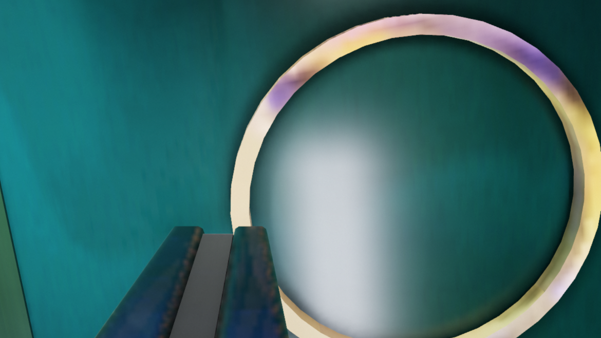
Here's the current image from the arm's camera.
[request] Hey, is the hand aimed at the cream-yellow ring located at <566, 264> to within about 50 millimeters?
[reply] No.
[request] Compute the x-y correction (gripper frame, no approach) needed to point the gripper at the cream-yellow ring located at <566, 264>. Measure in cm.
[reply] It's 7.7 centimeters right and 1.7 centimeters down.
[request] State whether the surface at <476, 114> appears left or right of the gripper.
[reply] Easy: right.
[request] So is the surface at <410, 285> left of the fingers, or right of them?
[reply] Easy: right.
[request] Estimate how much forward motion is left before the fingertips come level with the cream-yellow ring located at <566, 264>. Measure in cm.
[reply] Around 5.8 centimeters to go.
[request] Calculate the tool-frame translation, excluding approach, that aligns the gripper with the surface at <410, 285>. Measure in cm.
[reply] The gripper should go 4.2 centimeters right and 2.5 centimeters down.
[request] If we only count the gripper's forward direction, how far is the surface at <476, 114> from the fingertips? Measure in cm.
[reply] Around 6.4 centimeters to go.
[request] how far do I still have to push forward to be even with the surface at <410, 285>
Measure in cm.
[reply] Estimated 6.5 centimeters.
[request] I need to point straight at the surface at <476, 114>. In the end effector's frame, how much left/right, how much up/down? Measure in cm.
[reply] In gripper coordinates, pointing the fingers straight at the surface at <476, 114> calls for a shift of 5.4 centimeters right and 1.8 centimeters up.
